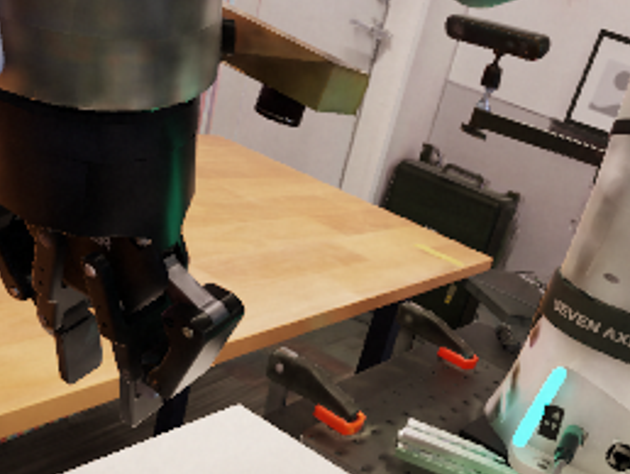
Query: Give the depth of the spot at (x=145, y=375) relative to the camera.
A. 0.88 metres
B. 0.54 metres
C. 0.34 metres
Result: C
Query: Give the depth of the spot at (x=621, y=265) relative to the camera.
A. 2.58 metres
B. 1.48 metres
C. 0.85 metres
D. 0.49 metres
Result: D
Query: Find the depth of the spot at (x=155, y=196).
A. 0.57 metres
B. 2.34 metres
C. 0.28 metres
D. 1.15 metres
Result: C
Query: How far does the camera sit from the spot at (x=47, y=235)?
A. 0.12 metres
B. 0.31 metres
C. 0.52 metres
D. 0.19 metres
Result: B
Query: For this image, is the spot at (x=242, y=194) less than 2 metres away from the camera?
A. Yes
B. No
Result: A
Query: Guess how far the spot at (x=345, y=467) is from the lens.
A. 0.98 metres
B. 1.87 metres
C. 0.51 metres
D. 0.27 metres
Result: C
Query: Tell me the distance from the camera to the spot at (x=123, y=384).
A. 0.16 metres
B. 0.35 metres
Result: B
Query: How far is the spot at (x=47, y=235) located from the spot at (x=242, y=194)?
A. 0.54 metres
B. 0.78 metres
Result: B
